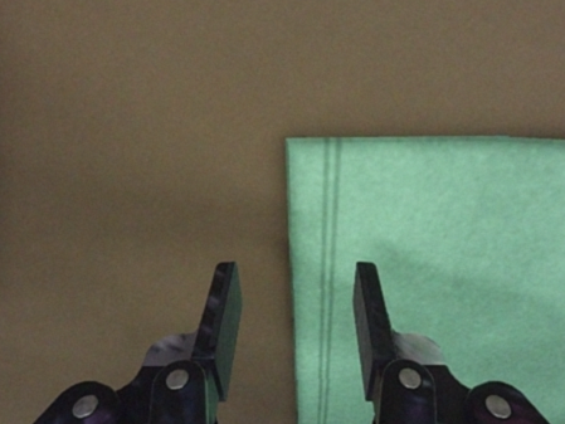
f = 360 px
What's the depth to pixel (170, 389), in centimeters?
8.1 cm.
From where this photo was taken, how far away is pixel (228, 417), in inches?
9.7 in.
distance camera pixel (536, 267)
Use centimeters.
14.9 cm.
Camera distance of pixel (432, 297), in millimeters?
167 mm.
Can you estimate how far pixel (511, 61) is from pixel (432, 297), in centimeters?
10.5 cm.
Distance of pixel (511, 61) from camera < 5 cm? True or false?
False.
